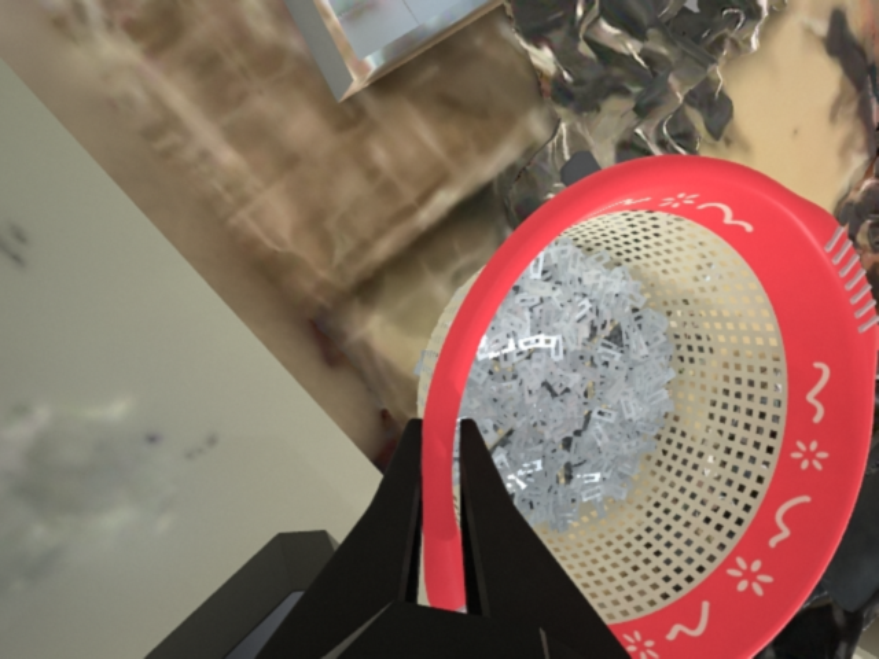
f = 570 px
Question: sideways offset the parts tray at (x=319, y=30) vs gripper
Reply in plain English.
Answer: Approximately 45 mm left.

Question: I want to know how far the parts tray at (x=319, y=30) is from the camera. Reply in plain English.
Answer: It's about 211 mm away.

